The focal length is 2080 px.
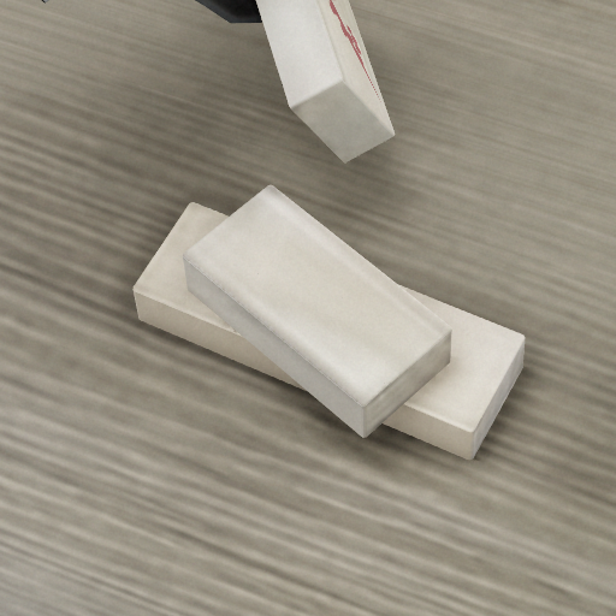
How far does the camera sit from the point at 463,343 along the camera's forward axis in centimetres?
48.9

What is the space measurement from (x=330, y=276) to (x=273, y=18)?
6.6cm

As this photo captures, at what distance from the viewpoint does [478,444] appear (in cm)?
48.6

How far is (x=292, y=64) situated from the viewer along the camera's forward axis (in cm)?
49.1

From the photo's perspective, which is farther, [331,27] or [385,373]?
[331,27]

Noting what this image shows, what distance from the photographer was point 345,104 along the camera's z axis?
1.608 ft

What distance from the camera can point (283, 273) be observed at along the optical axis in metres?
0.48

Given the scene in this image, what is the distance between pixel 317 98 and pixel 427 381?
0.07m

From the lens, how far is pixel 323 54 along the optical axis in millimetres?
488

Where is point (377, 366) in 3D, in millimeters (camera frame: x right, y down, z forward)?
(16, 13, 468)

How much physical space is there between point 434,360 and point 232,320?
0.05 metres

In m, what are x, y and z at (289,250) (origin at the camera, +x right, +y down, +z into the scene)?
(-0.004, -0.013, 0.487)

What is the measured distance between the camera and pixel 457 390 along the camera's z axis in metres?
0.48

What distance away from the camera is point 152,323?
50.9cm

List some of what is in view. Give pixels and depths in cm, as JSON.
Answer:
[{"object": "light wooden block", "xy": [307, 63], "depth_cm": 48.9}]

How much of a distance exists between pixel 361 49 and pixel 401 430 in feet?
0.32

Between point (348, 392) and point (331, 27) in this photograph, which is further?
point (331, 27)

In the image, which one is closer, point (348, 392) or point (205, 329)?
point (348, 392)
